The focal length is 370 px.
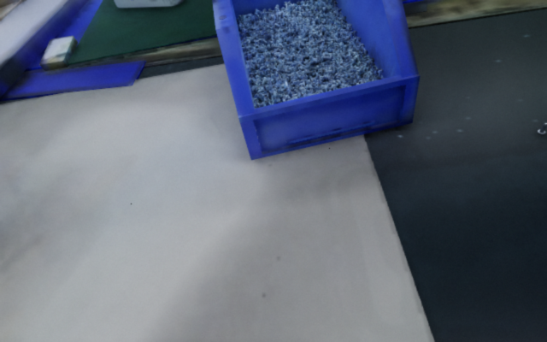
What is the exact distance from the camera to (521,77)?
0.263 metres

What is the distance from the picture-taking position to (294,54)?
0.936 feet

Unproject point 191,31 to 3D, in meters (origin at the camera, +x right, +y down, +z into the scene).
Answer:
(-0.086, -0.145, 0.381)

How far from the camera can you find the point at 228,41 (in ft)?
0.737

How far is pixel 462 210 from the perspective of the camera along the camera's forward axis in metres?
0.201

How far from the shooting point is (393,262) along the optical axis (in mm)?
186

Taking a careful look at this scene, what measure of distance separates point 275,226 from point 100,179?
13.6 centimetres

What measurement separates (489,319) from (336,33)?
0.735 ft

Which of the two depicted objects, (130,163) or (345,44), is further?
(345,44)

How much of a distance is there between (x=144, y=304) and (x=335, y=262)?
10.2cm

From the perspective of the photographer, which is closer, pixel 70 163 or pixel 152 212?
pixel 152 212

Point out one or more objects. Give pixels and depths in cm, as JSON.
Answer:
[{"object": "blue screw tray", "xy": [389, 50], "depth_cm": 23.1}]

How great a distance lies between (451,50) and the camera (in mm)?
297

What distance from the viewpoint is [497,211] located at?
7.77 inches

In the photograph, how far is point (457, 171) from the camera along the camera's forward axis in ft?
0.717

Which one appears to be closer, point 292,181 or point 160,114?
point 292,181

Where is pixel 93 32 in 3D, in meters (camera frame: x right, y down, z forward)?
(-0.205, -0.158, 0.418)

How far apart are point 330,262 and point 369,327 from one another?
0.036 metres
